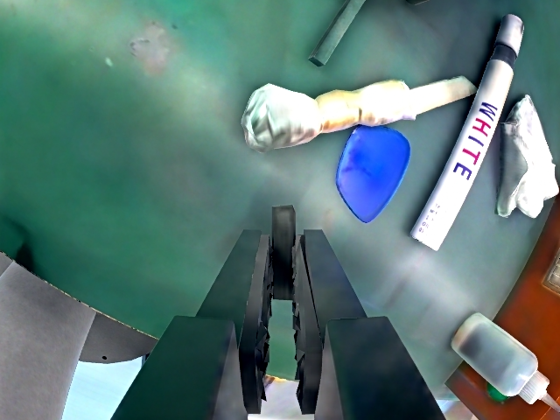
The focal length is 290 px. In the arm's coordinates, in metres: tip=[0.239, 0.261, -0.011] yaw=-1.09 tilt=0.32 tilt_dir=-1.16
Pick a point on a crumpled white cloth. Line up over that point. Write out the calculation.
Crumpled white cloth: pixel (530, 148)
Where the gripper would land: (251, 213)
Offset right in the picture ≈ 0.169 m
Offset up in the picture ≈ 0.029 m
Picture right, in the arm's axes = (cos(yaw), sin(yaw)) = (cos(-1.09), sin(-1.09)) = (0.462, -0.887)
Picture up, in the arm's axes = (-sin(yaw), cos(yaw)) = (0.887, 0.462)
Move = offset right × picture right + offset up × picture up = 0.169 × (0.462, -0.887) + 0.029 × (0.887, 0.462) = (0.104, -0.137) m
New position = tip + move = (0.239, 0.261) + (0.104, -0.137) = (0.343, 0.124) m
Length of the move = √(0.104² + (-0.137)²) = 0.172 m
Already lined up (within 0.02 m)? 0.172 ≥ 0.02, so no
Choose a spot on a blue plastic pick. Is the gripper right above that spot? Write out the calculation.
Blue plastic pick: pixel (370, 175)
Where the gripper would land: (251, 213)
Offset right in the picture ≈ 0.049 m
Offset up in the picture ≈ 0.012 m
Picture right, in the arm's axes = (cos(yaw), sin(yaw)) = (cos(-1.09), sin(-1.09)) = (0.462, -0.887)
Picture up, in the arm's axes = (-sin(yaw), cos(yaw)) = (0.887, 0.462)
Move = offset right × picture right + offset up × picture up = 0.049 × (0.462, -0.887) + 0.012 × (0.887, 0.462) = (0.033, -0.038) m
New position = tip + move = (0.239, 0.261) + (0.033, -0.038) = (0.272, 0.223) m
Length of the move = √(0.033² + (-0.038)²) = 0.050 m
Lined up (within 0.02 m)? 0.050 ≥ 0.02, so no
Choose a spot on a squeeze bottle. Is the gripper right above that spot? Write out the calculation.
Squeeze bottle: pixel (472, 338)
Where the gripper would land: (251, 213)
Offset right in the picture ≈ 0.155 m
Offset up in the picture ≈ -0.109 m
Picture right, in the arm's axes = (cos(yaw), sin(yaw)) = (cos(-1.09), sin(-1.09)) = (0.462, -0.887)
Picture up, in the arm's axes = (-sin(yaw), cos(yaw)) = (0.887, 0.462)
Move = offset right × picture right + offset up × picture up = 0.155 × (0.462, -0.887) + (-0.109) × (0.887, 0.462) = (-0.025, -0.188) m
New position = tip + move = (0.239, 0.261) + (-0.025, -0.188) = (0.214, 0.073) m
Length of the move = √((-0.025)² + (-0.188)²) = 0.190 m
Lined up (within 0.02 m)? 0.190 ≥ 0.02, so no
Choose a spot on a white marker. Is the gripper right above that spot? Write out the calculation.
White marker: pixel (451, 180)
Where the gripper would land: (251, 213)
Offset right in the picture ≈ 0.090 m
Offset up in the picture ≈ 0.010 m
Picture right, in the arm's axes = (cos(yaw), sin(yaw)) = (cos(-1.09), sin(-1.09)) = (0.462, -0.887)
Picture up, in the arm's axes = (-sin(yaw), cos(yaw)) = (0.887, 0.462)
Move = offset right × picture right + offset up × picture up = 0.090 × (0.462, -0.887) + 0.010 × (0.887, 0.462) = (0.050, -0.075) m
New position = tip + move = (0.239, 0.261) + (0.050, -0.075) = (0.289, 0.186) m
Length of the move = √(0.050² + (-0.075)²) = 0.090 m
Lined up (within 0.02 m)? 0.090 ≥ 0.02, so no
